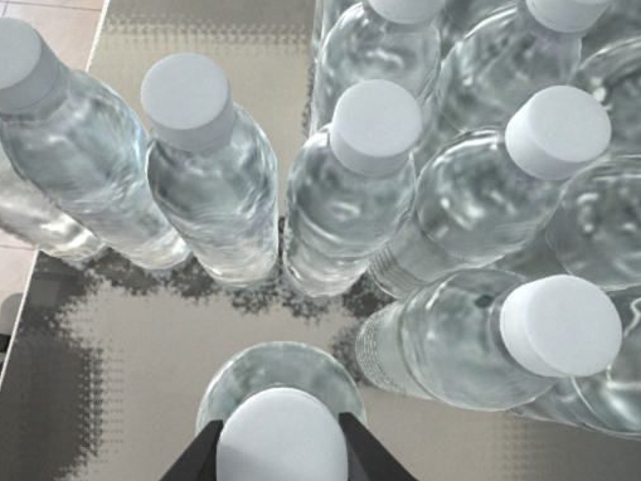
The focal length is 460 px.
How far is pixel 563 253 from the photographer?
213 millimetres

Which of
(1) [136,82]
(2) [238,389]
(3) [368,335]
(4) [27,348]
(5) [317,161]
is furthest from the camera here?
(1) [136,82]

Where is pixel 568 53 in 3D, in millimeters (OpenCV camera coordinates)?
(100, -75, 191)

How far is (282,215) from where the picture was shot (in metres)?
0.354

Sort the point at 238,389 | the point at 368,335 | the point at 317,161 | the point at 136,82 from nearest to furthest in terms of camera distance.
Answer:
the point at 238,389
the point at 317,161
the point at 368,335
the point at 136,82

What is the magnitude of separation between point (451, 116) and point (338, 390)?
154 millimetres

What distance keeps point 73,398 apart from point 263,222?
0.674ft

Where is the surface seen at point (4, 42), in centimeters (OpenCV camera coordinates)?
(-10.1, -6.3, 14.0)

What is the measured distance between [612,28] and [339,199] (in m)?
0.173

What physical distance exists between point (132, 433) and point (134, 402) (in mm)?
20

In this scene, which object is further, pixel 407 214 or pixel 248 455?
pixel 407 214

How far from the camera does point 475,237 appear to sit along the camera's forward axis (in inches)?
7.58

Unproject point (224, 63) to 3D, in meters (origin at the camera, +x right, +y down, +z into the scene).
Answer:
(-0.082, -0.151, 0.386)

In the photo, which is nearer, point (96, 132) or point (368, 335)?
point (96, 132)

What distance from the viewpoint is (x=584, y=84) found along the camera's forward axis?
0.219m

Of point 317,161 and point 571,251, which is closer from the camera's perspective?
point 317,161

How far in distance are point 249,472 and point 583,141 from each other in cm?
13.7

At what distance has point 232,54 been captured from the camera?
0.389 meters

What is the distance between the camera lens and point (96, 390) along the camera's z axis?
12.16 inches

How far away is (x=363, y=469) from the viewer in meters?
0.080

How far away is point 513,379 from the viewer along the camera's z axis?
0.154m

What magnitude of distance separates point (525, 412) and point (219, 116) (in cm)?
21.8

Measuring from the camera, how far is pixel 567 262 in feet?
0.704
